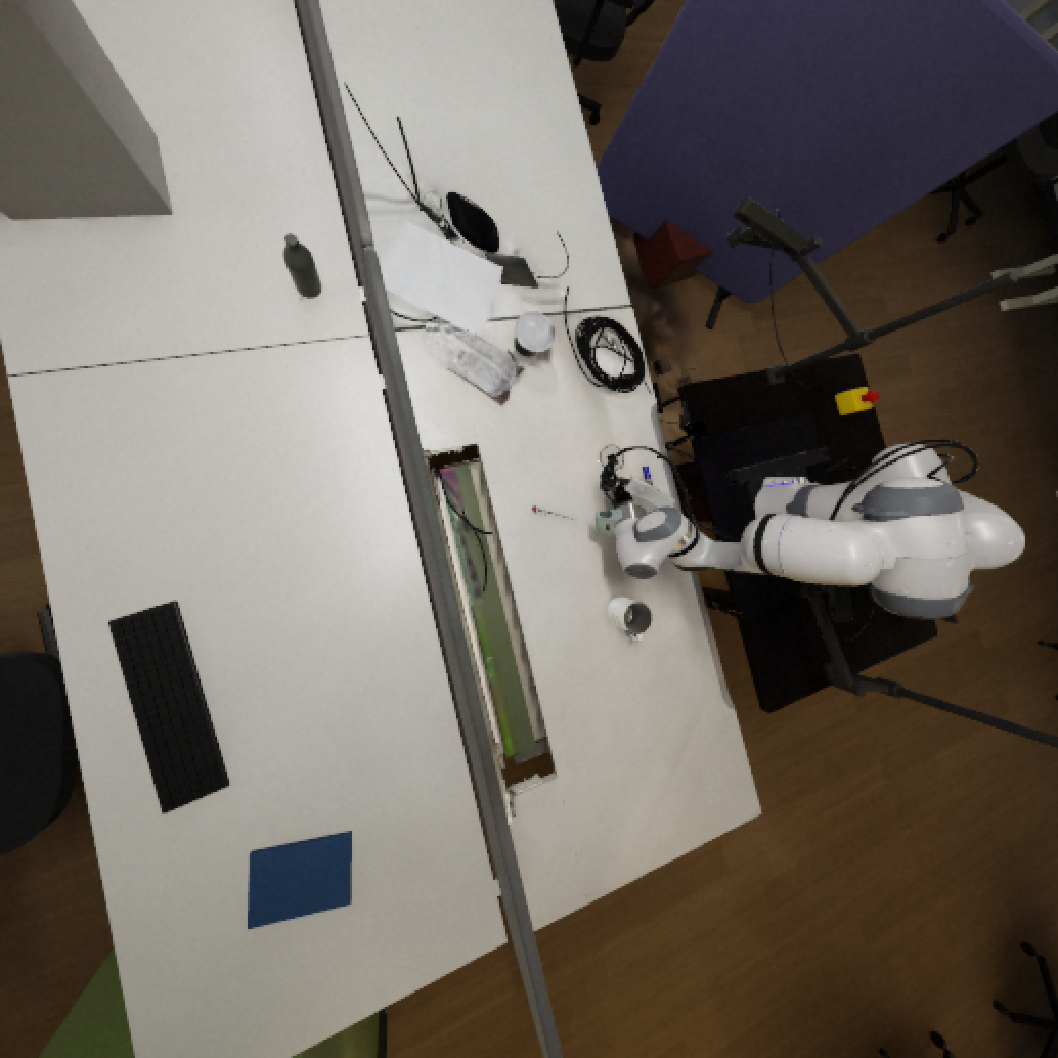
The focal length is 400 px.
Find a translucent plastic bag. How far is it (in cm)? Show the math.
Position in the image: (441, 336)
Endpoints: (425, 323), (513, 384)
Span in the image = sqrt((513 - 425)^2 + (384 - 323)^2) = 107 px
True span: about 29.2 cm
Distance from the camera = focal length * true span / span in the image = 400 * 29.2 / 107 = 109.2 cm
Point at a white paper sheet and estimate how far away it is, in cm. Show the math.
Position in the image: (441, 267)
Endpoints: (384, 250), (495, 303)
Span in the image = sqrt((495 - 384)^2 + (303 - 250)^2) = 123 px
True span: about 33.2 cm
Distance from the camera = focal length * true span / span in the image = 400 * 33.2 / 123 = 108.0 cm
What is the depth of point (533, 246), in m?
1.22
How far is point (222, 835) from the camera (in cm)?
88.7
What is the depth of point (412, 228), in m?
1.12
